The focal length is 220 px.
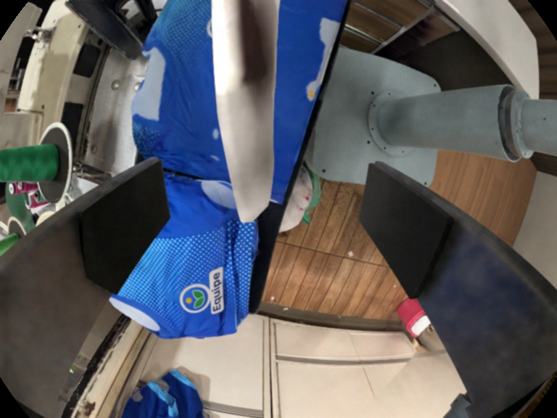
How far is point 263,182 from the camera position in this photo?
15.0 cm

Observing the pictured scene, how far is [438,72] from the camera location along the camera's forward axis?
616 millimetres

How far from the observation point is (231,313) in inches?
13.85

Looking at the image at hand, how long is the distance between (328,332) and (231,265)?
1.31m

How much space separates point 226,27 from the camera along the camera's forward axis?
3.04 inches

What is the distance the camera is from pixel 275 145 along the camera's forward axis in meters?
0.33

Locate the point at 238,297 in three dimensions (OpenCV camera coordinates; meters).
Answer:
(-0.067, 0.150, 0.354)

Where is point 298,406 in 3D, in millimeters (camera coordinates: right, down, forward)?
(92, 909, 751)

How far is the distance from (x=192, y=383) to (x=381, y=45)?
1558 millimetres

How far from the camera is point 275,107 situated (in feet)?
1.03

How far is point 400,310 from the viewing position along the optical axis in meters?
1.33

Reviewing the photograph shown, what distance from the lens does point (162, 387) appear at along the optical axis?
0.61 m

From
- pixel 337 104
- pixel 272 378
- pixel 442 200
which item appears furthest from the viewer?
pixel 272 378

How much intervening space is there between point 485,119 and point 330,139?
0.51 metres

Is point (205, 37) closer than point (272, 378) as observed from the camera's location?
Yes

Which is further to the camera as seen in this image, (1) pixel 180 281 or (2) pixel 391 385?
(2) pixel 391 385

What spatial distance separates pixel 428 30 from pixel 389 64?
242 mm
